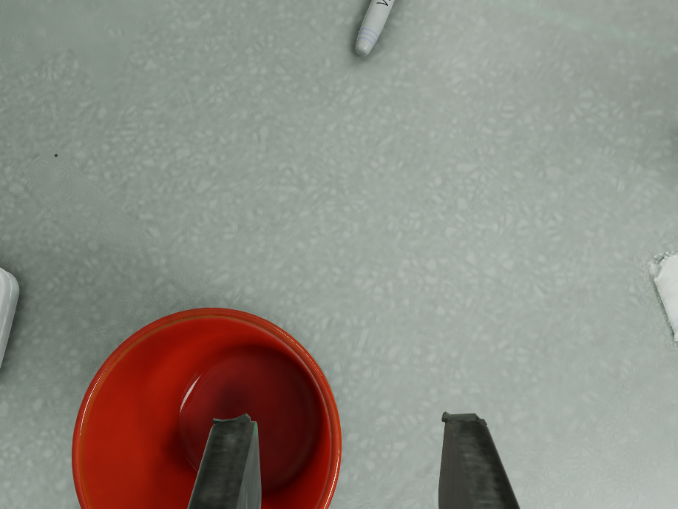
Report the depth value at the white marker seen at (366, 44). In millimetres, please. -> The camera is 288 millimetres from the white marker seen at (366, 44).
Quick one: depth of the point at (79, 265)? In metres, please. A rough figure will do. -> Maybe 0.28 metres.
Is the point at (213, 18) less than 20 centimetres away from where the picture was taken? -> no
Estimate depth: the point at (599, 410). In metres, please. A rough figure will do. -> Somewhere near 0.26 metres.
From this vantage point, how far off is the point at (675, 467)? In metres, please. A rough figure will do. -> Somewhere near 0.25 metres.
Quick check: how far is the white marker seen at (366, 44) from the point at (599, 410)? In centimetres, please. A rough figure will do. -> Around 21 centimetres.
